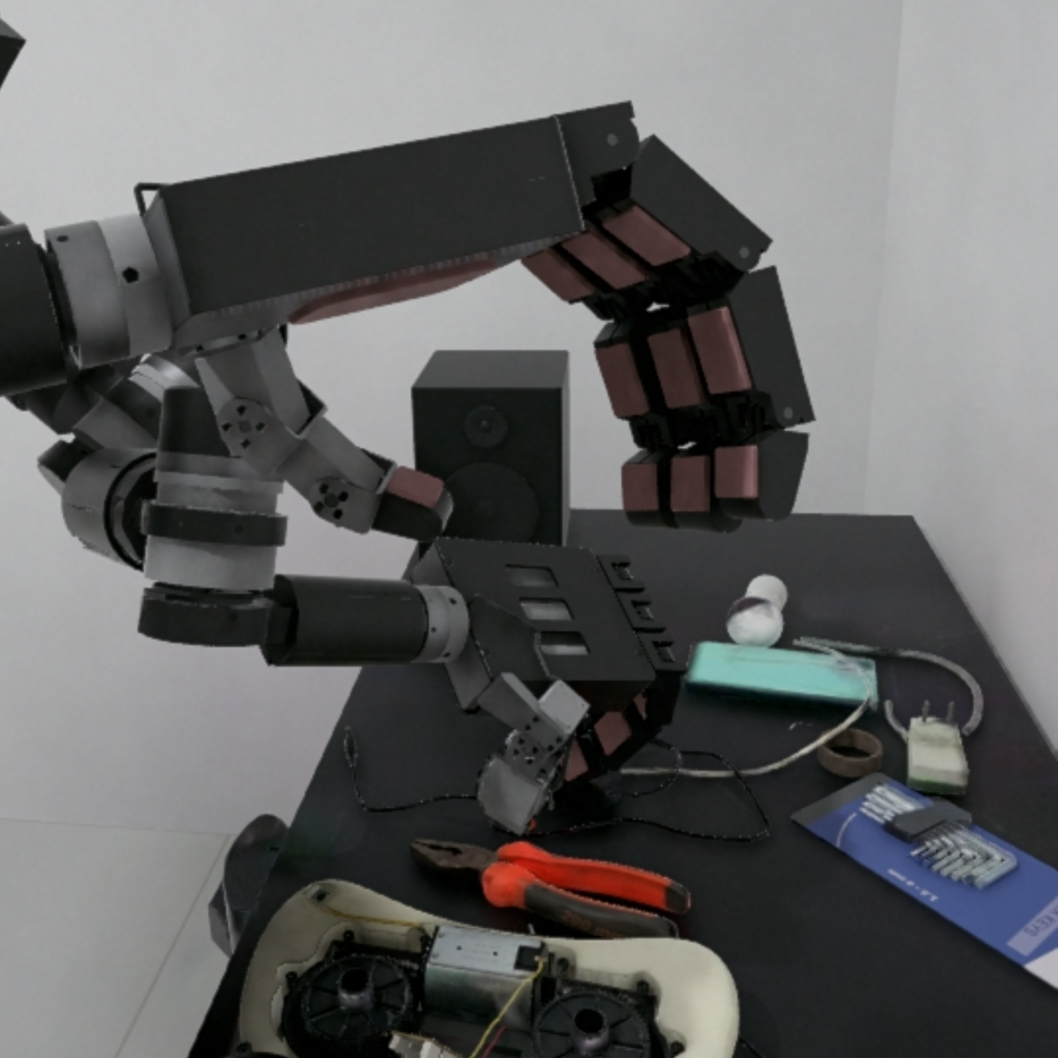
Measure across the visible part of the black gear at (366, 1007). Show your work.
True span ~ 6.5 cm
Opposite edges: (301, 1007), (412, 1007)
Apparent span = 412 - 301 = 111 px
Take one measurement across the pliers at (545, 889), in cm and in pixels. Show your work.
True span ~ 4.4 cm
Opposite edges: (540, 914), (554, 855)
Apparent span = sqrt((554 - 540)**2 + (914 - 855)**2) = 61 px
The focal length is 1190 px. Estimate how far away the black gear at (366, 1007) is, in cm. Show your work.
Depth = focal length * true span / apparent span = 1190 * 6.5 / 111 = 69.7 cm
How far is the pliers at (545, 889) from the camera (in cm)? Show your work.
Depth = focal length * true span / apparent span = 1190 * 4.4 / 61 = 85.8 cm
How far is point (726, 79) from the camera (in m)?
1.703
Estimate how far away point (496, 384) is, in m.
1.329
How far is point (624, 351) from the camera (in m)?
0.470
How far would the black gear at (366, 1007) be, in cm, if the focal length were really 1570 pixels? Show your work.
Depth = focal length * true span / apparent span = 1570 * 6.5 / 111 = 91.9 cm
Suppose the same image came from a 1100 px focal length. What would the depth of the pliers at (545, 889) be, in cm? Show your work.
Depth = focal length * true span / apparent span = 1100 * 4.4 / 61 = 79.3 cm
